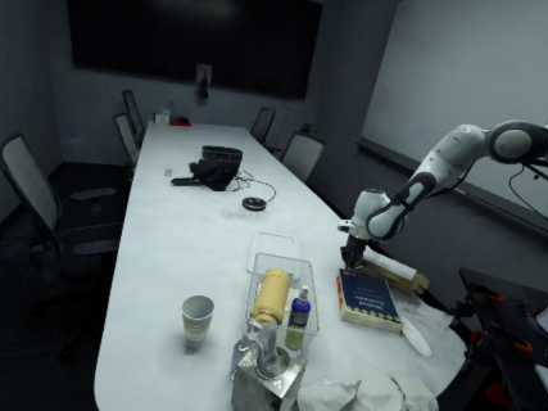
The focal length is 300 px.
Tell me the distance from the viewpoint to point (490, 167).
[A] 94 centimeters
[B] 267 centimeters
[C] 133 centimeters
[D] 188 centimeters
Answer:
[D]
How far does the tissue at pixel (268, 342) lie from the point of view of this shot?
[A] 172 centimeters
[B] 104 centimeters
[C] 284 centimeters
[D] 63 centimeters
Answer:
[D]
Point (520, 248): less than 400 centimeters from camera?
[A] No
[B] Yes
Answer:
[B]
Which one is deeper in the image, the chair at pixel (23, 172) or the book at pixel (368, 307)?
[A] the chair
[B] the book
Answer:
[A]
the depth at point (220, 179)?
[A] 180 centimeters
[B] 812 centimeters
[C] 383 centimeters
[D] 1722 centimeters
Answer:
[A]
I need the actual distance from the chair at pixel (23, 172) to the book at pixel (368, 307), not the on-screen one.
[A] 155 centimeters
[B] 99 centimeters
Answer:
[A]
What's the range from the camera to point (271, 218)?
[A] 156 centimeters
[B] 106 centimeters
Answer:
[A]
Give me the depth of point (469, 251).
[A] 1444 centimeters
[B] 390 centimeters
[C] 750 centimeters
[D] 202 centimeters
Answer:
[D]
